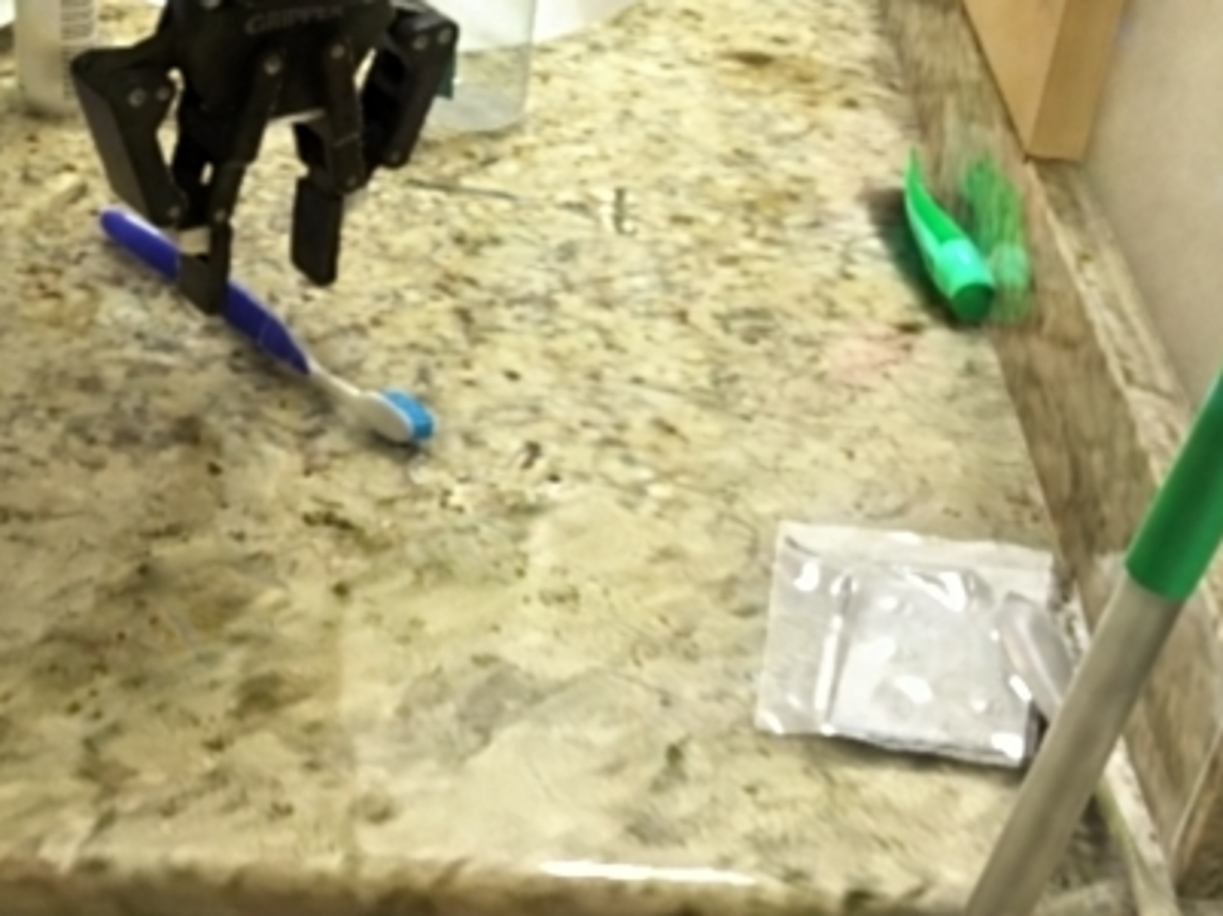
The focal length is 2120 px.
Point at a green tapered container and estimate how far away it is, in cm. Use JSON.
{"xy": [941, 254], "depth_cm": 88.4}
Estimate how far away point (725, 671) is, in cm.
66.9
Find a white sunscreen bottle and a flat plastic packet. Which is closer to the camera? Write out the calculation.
White sunscreen bottle: at (68, 28), depth ≈ 87.4 cm
Flat plastic packet: at (914, 622), depth ≈ 69.4 cm
Compare the depths: 69.4 < 87.4
Closer to the camera: flat plastic packet
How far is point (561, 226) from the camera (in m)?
0.889
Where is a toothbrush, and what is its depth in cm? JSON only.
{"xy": [257, 327], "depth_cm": 76.9}
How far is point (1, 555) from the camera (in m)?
0.658
